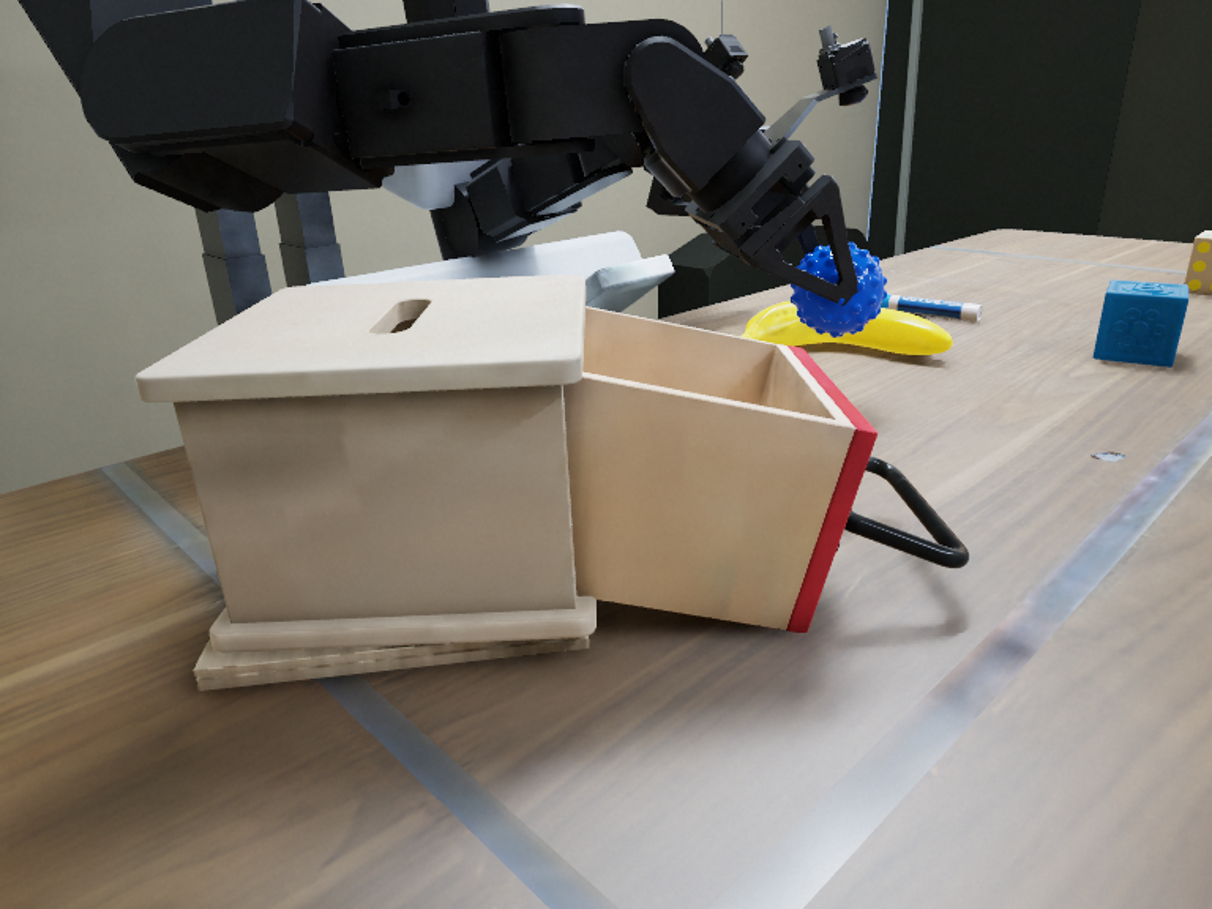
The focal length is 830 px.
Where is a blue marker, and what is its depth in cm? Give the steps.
Location: (957, 313)
Edges: (888, 302), (981, 313)
Size in the image = sqrt((981 - 888)**2 + (313 - 302)**2) = 94 px
True size ~ 8.7 cm
Depth = focal length * true size / size in the image = 830 * 8.7 / 94 = 76.8 cm
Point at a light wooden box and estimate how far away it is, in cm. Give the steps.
Location: (444, 499)
Edges: (191, 472), (567, 456)
Size in the image = sqrt((567 - 191)**2 + (472 - 456)**2) = 376 px
True size ~ 13.4 cm
Depth = focal length * true size / size in the image = 830 * 13.4 / 376 = 29.6 cm
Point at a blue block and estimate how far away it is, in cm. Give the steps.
Location: (1129, 308)
Edges: (1136, 364), (1145, 282)
Size in the image = sqrt((1145 - 1136)**2 + (364 - 282)**2) = 82 px
True size ~ 6.5 cm
Depth = focal length * true size / size in the image = 830 * 6.5 / 82 = 65.8 cm
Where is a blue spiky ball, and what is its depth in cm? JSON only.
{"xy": [821, 317], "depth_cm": 53.8}
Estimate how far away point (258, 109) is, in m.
0.474
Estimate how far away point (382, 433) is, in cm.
28.9
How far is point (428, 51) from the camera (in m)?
0.471
